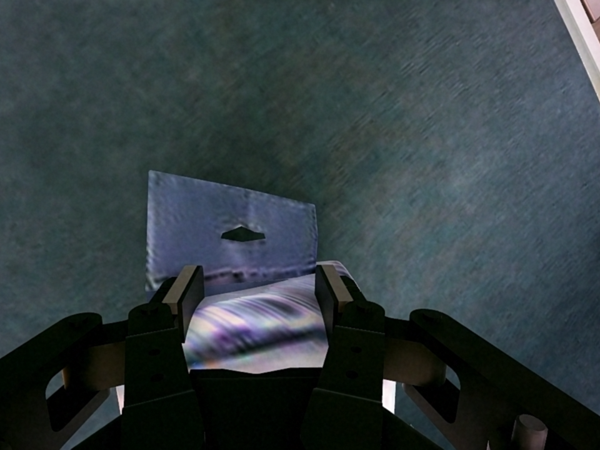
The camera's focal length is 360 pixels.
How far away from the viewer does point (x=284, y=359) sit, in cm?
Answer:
12.0 cm
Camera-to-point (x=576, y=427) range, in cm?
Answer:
6.9 cm
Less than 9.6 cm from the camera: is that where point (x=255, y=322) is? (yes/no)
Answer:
no
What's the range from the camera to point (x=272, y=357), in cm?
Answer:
11.9 cm
